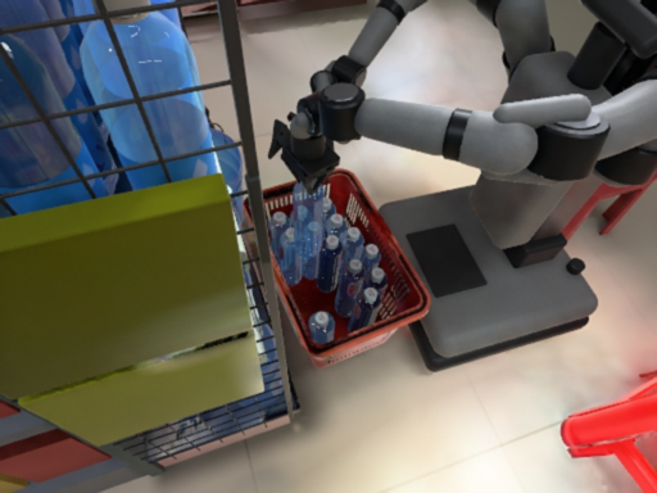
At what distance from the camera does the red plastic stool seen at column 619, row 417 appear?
approximately 1.028 metres
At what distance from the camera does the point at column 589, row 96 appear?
approximately 0.766 metres
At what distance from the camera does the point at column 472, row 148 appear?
approximately 0.551 metres
